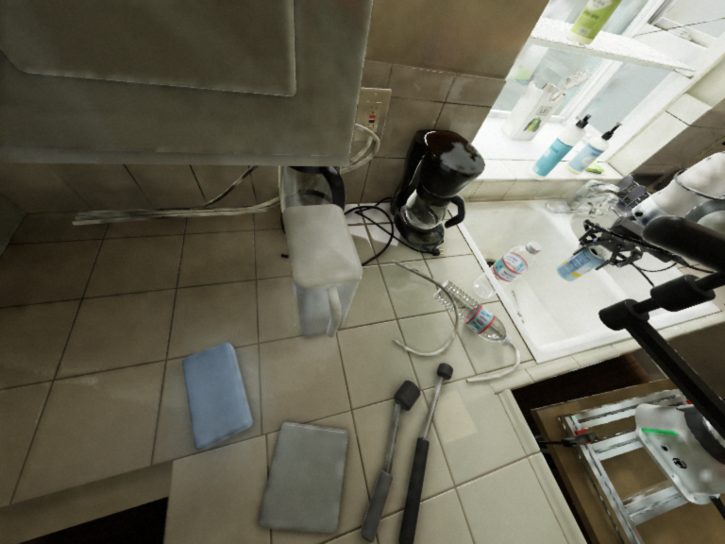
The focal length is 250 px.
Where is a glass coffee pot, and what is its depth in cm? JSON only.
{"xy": [430, 208], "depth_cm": 65.3}
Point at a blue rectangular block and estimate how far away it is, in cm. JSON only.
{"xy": [215, 373], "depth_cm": 42.5}
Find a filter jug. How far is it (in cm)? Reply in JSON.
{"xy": [328, 265], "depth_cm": 36.3}
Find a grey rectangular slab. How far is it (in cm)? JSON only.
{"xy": [306, 478], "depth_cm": 39.6}
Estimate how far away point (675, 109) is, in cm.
90.2
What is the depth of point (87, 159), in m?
0.22
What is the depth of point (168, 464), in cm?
38.7
